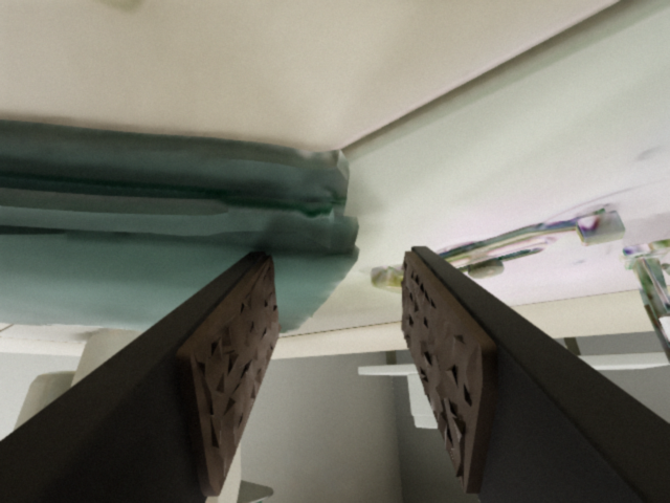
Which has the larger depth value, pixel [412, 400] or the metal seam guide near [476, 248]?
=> I'd go with pixel [412, 400].
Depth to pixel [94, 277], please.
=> The depth is 90 millimeters.
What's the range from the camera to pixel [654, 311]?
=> That's 91 millimeters.
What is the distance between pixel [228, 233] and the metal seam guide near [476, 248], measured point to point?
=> The distance is about 80 millimeters.
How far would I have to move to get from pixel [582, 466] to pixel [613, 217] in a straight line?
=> Around 84 millimeters.
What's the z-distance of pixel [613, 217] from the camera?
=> 79 millimeters.
